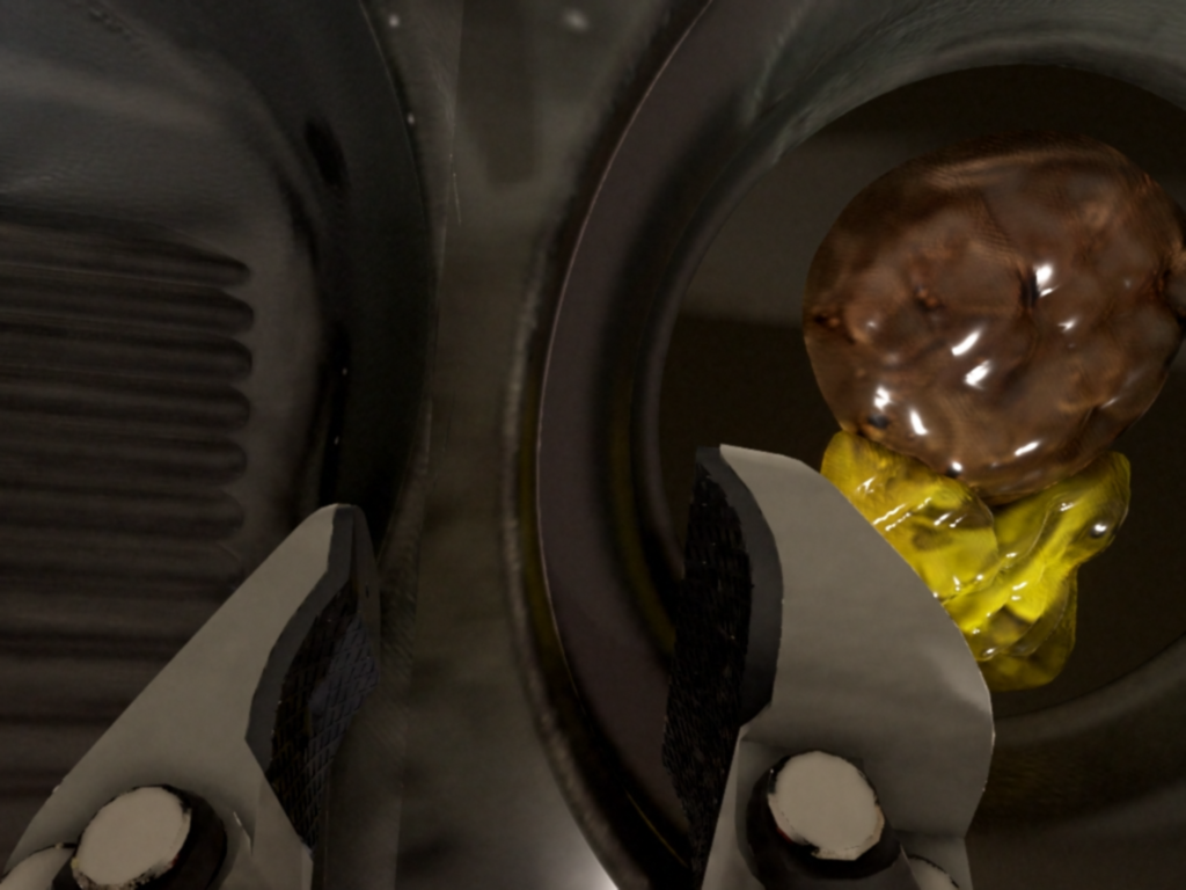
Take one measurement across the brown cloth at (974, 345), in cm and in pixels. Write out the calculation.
Physical size ≈ 15.7 cm
Opposite edges: (913, 460), (1087, 136)
Apparent size = sqrt((1087 - 913)^2 + (460 - 136)^2) = 368 px
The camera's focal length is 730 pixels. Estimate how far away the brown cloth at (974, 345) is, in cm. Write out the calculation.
Depth = focal length * physical size / apparent size = 730 * 15.7 / 368 = 31.1 cm
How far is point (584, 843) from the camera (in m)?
0.21
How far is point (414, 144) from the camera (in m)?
0.17
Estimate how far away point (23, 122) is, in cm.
27.2
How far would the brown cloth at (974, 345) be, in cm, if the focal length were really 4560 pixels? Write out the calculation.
Depth = focal length * physical size / apparent size = 4560 * 15.7 / 368 = 194.5 cm
